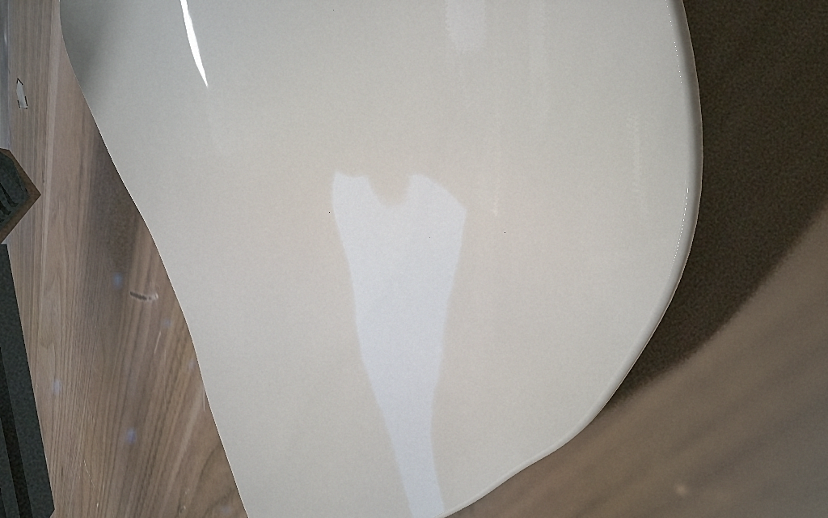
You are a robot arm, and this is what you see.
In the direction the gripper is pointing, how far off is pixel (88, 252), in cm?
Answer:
35.8cm
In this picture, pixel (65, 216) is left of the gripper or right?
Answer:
left
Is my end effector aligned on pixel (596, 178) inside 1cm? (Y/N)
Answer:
N
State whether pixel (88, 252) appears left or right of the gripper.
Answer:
left
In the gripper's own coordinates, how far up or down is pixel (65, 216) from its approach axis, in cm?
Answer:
down: 10.7cm
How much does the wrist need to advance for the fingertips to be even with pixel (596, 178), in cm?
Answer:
5.9cm
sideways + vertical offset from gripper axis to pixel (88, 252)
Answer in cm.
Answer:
left: 16.1cm and down: 11.7cm
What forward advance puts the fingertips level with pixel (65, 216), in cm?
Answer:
38.4cm
